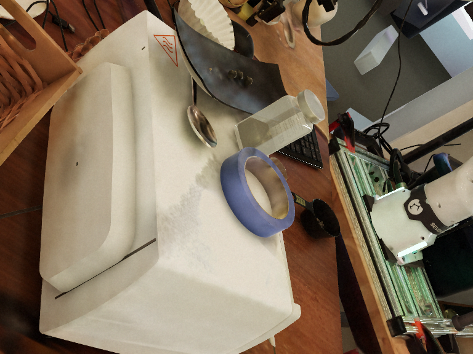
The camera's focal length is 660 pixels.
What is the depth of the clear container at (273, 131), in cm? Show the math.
Real size ≈ 5.4 cm
Edges: (261, 110), (282, 147)
Size in the image = √((282 - 261)² + (147 - 110)²) = 43 px
Depth = focal length × real size / size in the image = 660 × 5.4 / 43 = 82.9 cm
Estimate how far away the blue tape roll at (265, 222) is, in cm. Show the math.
Real size ≈ 10.3 cm
Edges: (234, 154), (280, 231)
Size in the image = √((280 - 234)² + (231 - 154)²) = 90 px
Depth = focal length × real size / size in the image = 660 × 10.3 / 90 = 75.5 cm
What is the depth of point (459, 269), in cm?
162.1
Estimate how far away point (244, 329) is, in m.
0.733
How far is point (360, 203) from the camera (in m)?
1.565
